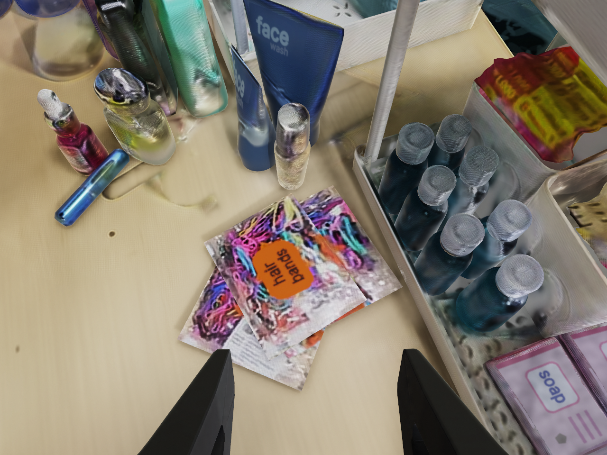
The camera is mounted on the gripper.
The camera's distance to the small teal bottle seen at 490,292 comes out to 31.1cm.
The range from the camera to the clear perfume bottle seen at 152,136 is 39.2cm.
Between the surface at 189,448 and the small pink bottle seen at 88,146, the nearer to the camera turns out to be the surface at 189,448.
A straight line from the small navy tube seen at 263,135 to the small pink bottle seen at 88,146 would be 15.0cm long.
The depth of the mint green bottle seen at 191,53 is 38.5cm.
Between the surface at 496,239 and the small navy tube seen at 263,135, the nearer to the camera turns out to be the surface at 496,239.
